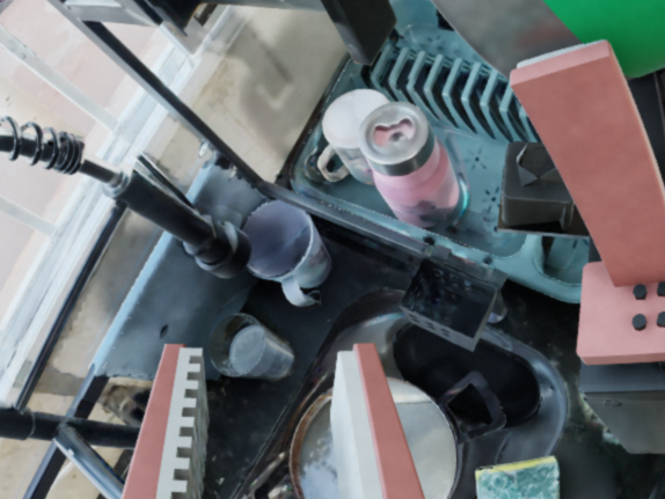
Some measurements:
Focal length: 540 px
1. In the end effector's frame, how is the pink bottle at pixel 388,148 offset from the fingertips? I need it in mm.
It's 119mm right, 108mm down and 397mm forward.
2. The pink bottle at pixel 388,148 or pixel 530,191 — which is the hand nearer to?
It's pixel 530,191 that's closer.
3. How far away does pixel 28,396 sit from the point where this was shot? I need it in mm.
I'd say 376mm.
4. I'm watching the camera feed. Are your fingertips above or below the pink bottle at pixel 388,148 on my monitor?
The fingertips appear below the pink bottle at pixel 388,148 in the photo.
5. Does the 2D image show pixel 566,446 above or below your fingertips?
In the 2D image, pixel 566,446 is below the fingertips.
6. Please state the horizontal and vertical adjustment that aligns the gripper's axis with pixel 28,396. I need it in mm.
Go 179mm left and 225mm down.
